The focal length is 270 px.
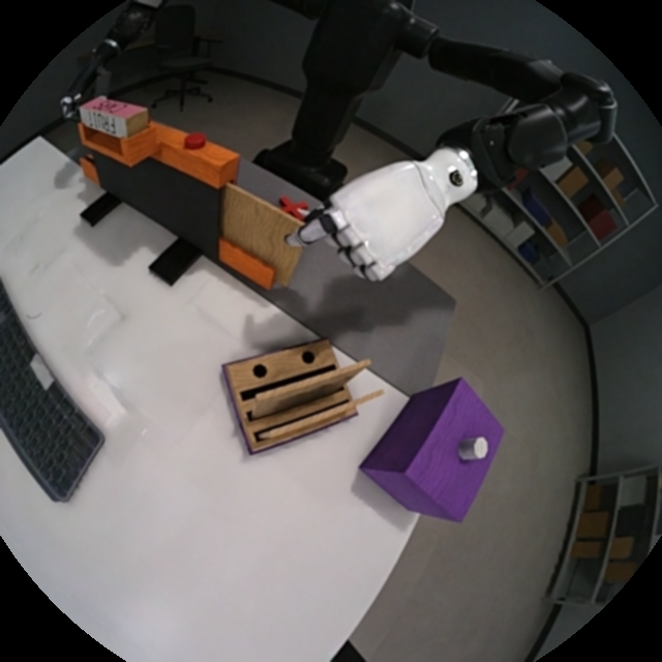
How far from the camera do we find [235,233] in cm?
30.6

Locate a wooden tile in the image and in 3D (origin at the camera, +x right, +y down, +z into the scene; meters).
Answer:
(344, 372), at (0.012, 0.037, 0.232)

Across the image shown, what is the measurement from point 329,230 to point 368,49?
507 mm

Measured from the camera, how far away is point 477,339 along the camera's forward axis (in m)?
1.623

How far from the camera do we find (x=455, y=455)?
9.79 inches

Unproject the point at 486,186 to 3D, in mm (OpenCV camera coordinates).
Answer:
(148, -137, 199)

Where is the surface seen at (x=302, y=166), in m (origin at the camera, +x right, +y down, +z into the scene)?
(-0.083, -0.480, 0.675)

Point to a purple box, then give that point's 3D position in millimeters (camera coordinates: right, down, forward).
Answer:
[442,474], at (116, 149, 235)

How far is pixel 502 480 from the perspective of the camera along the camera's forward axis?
4.134ft

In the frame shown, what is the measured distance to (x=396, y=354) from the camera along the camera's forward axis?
0.403 metres

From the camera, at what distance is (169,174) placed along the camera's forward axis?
0.803 feet

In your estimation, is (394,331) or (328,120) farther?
(328,120)

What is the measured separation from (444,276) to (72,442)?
197.6cm

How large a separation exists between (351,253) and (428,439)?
19.5cm

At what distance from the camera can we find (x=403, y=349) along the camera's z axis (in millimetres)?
412

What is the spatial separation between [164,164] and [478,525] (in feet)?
6.198

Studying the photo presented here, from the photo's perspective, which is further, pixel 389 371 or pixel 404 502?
pixel 389 371

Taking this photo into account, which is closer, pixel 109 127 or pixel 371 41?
pixel 109 127

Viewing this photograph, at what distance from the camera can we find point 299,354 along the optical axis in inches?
12.33
